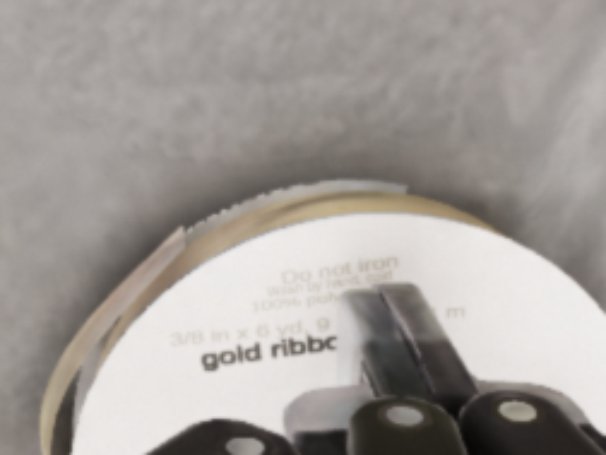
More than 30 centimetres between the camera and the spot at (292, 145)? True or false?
False

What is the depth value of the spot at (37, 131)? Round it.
Roughly 19 centimetres

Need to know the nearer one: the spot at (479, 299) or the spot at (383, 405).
The spot at (383, 405)

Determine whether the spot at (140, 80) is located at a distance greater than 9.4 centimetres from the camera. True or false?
True

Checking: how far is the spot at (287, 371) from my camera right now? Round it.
Roughly 19 centimetres

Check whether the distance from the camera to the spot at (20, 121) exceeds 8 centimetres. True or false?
True

